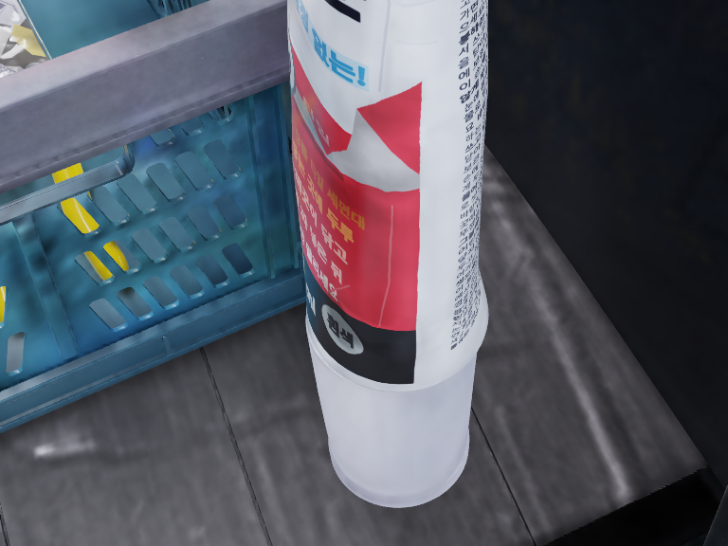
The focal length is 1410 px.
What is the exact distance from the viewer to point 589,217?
0.49 metres

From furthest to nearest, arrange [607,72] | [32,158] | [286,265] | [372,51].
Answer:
[286,265] → [607,72] → [32,158] → [372,51]

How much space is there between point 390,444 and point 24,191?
12.14 inches

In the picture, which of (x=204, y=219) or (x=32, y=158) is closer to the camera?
(x=32, y=158)

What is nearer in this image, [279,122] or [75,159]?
[75,159]

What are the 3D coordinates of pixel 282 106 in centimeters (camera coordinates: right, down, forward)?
(-2.5, -5.1, 43.3)

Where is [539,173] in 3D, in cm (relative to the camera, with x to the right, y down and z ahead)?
(6.4, -3.6, 51.2)

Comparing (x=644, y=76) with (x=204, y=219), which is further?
(x=204, y=219)

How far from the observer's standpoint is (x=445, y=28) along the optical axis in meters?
0.18

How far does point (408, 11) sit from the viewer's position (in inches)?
6.91

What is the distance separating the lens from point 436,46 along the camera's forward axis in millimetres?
181

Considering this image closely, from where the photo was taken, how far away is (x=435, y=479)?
29.1 centimetres

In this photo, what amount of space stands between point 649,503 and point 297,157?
10.72 inches

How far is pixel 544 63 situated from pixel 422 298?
26.3cm

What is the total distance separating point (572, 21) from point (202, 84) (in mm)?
120

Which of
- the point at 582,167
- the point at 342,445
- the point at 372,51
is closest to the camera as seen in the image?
the point at 372,51

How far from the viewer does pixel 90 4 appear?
600mm

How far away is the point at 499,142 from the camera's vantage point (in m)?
0.54

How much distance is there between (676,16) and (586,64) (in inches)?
2.50

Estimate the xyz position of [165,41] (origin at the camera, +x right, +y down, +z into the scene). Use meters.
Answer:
(-0.054, -0.063, 0.383)

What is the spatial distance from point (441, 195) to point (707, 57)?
19.2 cm

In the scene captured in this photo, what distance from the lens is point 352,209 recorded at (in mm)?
214

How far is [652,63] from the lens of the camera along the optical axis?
40.3cm
